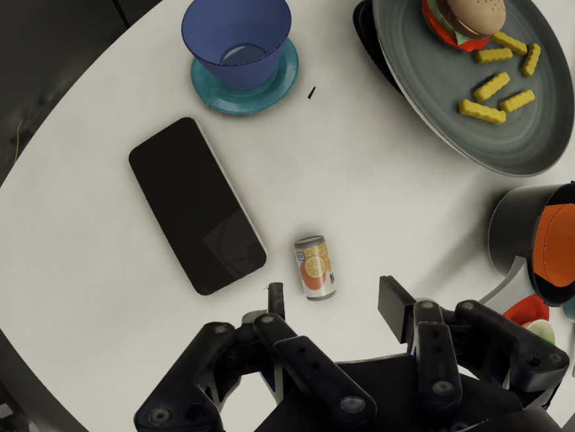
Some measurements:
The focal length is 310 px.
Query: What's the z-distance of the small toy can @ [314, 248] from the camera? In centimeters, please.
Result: I'd say 24.3 cm.
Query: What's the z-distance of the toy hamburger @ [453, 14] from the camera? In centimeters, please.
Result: I'd say 19.1 cm.
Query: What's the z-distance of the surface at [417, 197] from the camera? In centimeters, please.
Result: I'd say 27.4 cm.
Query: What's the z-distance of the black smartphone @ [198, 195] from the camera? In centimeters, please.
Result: I'd say 24.9 cm.
